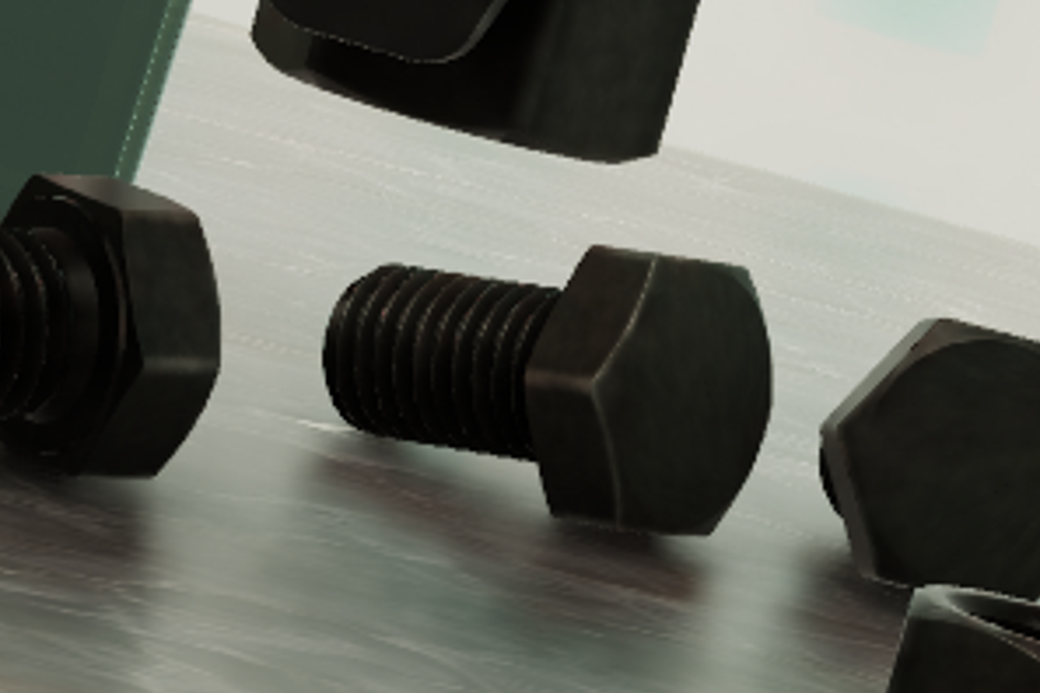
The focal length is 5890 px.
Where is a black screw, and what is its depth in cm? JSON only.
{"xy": [677, 372], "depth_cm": 46.3}
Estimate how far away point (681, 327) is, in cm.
46.3
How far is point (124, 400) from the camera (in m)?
0.413
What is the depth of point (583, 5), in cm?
31.4
